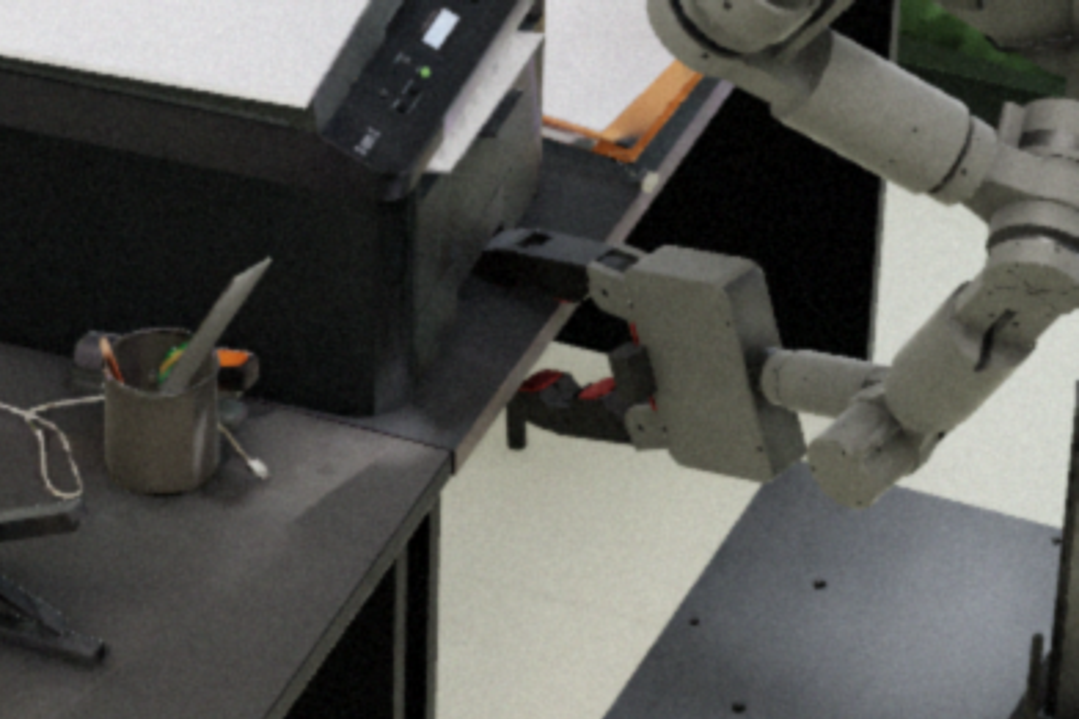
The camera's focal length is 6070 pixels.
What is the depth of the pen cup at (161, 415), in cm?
471.3
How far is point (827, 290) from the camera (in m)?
5.95
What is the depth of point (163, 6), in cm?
463.5
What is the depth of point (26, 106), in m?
4.68
